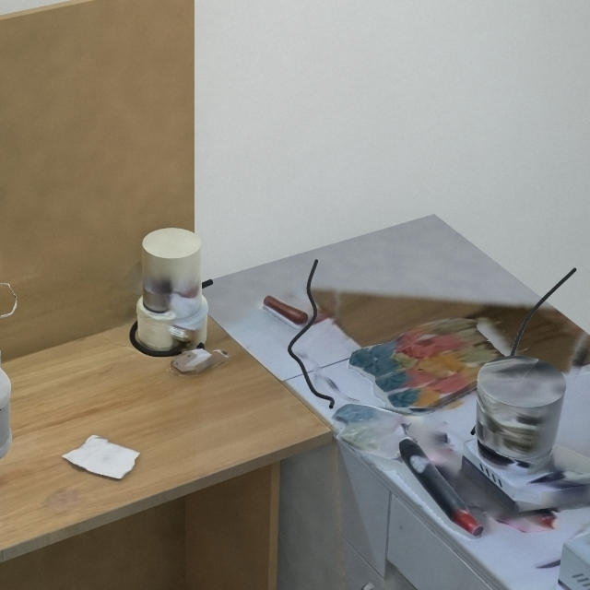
Input: The reddish-brown cylinder at <279, 308> is how far from the white paper towel at <107, 453> (m)? Answer in JSON.
Output: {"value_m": 0.55}
Input: Am I right that pixel <517, 410> is closer to the camera than pixel <305, 585>, or not? Answer in JSON.
Output: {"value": true}
Input: Give the 3D distance separating pixel <127, 263> and pixel <126, 550>. In m, please. Answer in JSON.
Output: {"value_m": 0.71}
